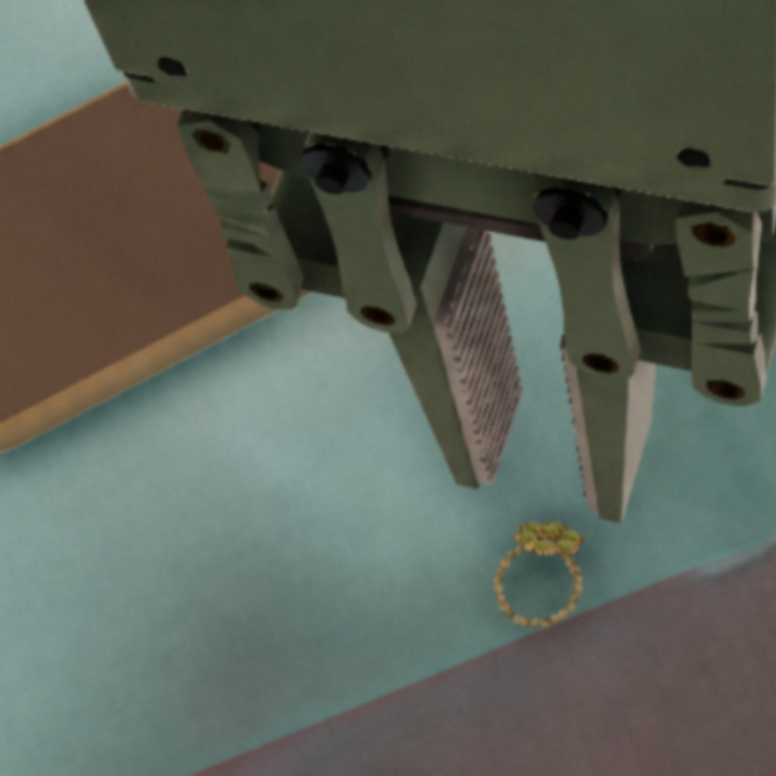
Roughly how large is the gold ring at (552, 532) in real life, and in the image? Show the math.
Real size ≈ 2.2 cm
Edge pixels: (536, 628), (540, 522)
Size in pixels = √((540 − 536)² + (628 − 522)²) = 106 px
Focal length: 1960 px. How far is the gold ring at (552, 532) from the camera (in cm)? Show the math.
Depth = focal length × real size / size in pixels = 1960 × 2.2 / 106 = 40.7 cm
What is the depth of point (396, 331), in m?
0.328
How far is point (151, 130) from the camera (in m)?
0.477
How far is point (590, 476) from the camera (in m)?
0.369
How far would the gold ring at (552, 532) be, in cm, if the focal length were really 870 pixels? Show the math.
Depth = focal length × real size / size in pixels = 870 × 2.2 / 106 = 18.1 cm
